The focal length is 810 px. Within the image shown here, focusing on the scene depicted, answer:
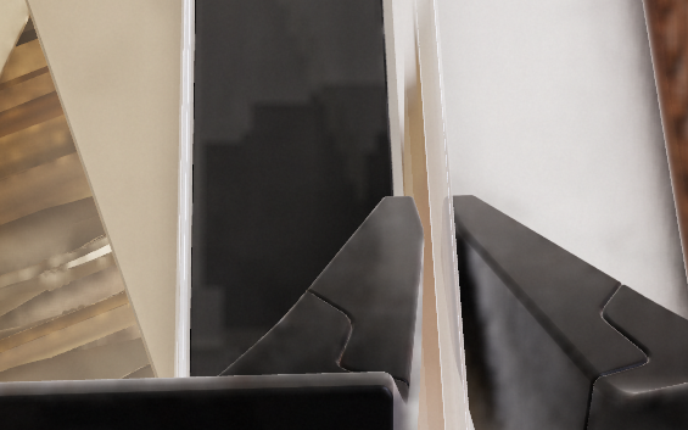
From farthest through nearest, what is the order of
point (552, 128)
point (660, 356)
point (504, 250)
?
point (552, 128)
point (504, 250)
point (660, 356)

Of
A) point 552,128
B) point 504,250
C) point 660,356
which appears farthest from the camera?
point 552,128

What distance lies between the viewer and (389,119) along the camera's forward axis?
16.4 centimetres

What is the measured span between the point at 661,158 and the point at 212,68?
3.98 inches

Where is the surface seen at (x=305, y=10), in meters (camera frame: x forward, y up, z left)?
(0.175, 0.044, 0.008)

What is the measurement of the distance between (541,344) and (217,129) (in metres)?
0.114

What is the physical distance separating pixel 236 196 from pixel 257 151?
1.0 cm

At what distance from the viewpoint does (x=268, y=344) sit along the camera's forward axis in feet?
0.219

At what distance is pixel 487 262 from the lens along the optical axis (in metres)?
0.085

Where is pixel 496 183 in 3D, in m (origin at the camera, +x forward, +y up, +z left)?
(0.179, 0.007, -0.034)

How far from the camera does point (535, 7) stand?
189 millimetres

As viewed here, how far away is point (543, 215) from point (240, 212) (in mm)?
66

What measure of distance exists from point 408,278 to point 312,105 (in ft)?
0.309

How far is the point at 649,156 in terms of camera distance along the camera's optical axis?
0.591 feet

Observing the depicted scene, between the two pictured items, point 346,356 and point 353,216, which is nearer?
point 346,356

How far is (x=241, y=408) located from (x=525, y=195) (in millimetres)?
149

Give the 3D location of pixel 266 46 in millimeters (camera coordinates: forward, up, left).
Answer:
(174, 36, 17)

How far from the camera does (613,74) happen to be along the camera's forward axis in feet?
0.607

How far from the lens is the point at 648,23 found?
0.178 m

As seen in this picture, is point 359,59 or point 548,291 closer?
point 548,291

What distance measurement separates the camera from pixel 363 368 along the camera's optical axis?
0.062 m

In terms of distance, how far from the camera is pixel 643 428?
0.053 metres

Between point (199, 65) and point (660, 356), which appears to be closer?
point (660, 356)
